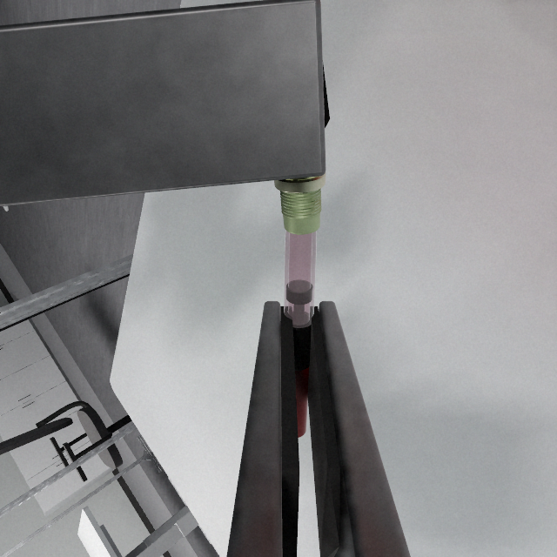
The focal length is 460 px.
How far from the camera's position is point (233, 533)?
2.60 inches

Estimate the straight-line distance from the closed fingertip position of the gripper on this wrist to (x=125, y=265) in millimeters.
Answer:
996

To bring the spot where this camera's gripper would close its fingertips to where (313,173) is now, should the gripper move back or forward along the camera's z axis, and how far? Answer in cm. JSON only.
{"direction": "back", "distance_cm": 4.0}

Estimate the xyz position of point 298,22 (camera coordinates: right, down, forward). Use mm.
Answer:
(3, -42, 75)

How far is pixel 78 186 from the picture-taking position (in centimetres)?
8.7

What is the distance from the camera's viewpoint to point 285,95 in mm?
81

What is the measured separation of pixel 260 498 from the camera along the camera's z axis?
7.1 cm

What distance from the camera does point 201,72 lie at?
7.8cm

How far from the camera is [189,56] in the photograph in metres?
0.077

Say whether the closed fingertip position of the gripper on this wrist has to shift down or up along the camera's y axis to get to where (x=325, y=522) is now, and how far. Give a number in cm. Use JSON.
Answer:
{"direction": "down", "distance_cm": 2.5}

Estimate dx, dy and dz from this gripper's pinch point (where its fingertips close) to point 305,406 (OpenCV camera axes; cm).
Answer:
(0.2, 1.8, 0.3)

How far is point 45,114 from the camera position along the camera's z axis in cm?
8.0

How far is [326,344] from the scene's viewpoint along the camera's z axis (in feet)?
0.345

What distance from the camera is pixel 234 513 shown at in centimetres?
6.9

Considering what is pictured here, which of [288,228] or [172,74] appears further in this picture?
[288,228]

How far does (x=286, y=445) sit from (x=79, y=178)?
62 mm

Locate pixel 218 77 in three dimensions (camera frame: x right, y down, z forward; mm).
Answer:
(-10, -35, 79)

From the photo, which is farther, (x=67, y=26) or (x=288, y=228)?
(x=288, y=228)

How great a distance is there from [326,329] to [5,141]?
76 millimetres

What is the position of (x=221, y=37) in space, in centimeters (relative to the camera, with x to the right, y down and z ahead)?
(-0.9, -4.0, 7.6)

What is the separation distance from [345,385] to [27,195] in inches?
2.84

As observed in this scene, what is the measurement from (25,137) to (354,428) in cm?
7.9

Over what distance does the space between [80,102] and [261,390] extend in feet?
0.205
